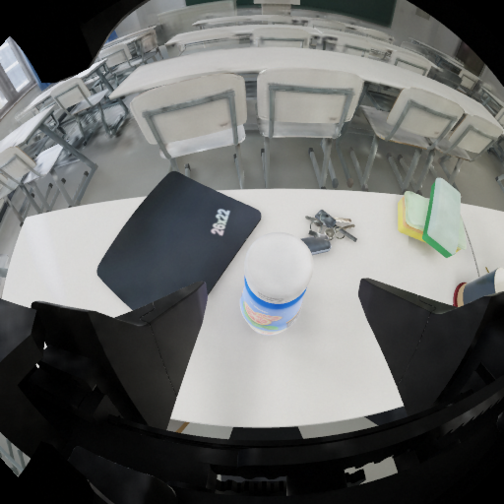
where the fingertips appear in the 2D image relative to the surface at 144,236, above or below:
Below.
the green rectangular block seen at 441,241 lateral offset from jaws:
28.5 cm to the right.
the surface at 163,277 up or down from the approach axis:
Down.
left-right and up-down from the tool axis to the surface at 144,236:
22.4 cm to the left and 3.8 cm down.
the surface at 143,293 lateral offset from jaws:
20.3 cm to the left.
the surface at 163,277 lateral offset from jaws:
16.9 cm to the left.
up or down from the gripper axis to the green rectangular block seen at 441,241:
Down.
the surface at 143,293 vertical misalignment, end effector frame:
11.6 cm down.
